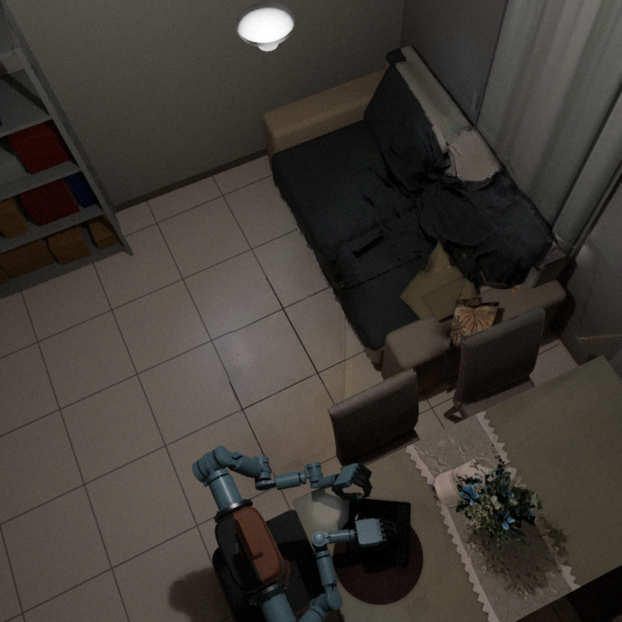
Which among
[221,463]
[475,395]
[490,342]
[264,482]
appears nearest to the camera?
[221,463]

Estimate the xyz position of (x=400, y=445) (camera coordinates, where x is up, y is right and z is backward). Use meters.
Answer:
(-0.704, 0.467, -3.405)

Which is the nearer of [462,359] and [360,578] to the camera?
[360,578]

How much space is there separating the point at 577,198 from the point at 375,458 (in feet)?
5.46

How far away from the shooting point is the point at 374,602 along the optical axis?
2.75m

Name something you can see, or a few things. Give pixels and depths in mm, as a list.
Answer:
- round brown placemat (384, 582): 2787 mm

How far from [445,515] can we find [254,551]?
3.225 feet

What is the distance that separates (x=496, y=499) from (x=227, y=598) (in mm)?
1538

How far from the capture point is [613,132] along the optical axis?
281.3 cm

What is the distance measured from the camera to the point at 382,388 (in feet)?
9.74

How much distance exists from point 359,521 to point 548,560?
2.732ft

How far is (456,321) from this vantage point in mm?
3483

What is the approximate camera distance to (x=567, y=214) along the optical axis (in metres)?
3.39

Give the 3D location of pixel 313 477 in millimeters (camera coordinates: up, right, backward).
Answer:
(-735, 9, -2883)

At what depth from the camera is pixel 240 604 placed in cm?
329.0

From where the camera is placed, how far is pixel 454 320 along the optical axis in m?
3.49

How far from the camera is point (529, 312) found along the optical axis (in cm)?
311.3

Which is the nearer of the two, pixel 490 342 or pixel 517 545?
pixel 517 545
